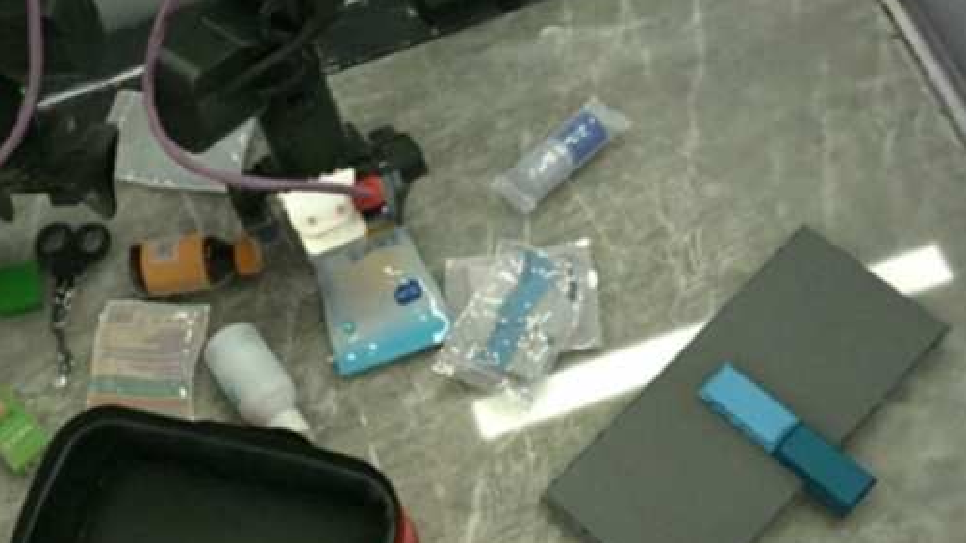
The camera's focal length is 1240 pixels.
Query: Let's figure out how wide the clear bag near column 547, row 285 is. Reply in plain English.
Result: The width across the clear bag near column 547, row 285 works out to 7.7 cm.
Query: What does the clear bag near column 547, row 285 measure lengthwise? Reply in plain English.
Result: In the real world, the longest dimension of the clear bag near column 547, row 285 is about 11.7 cm.
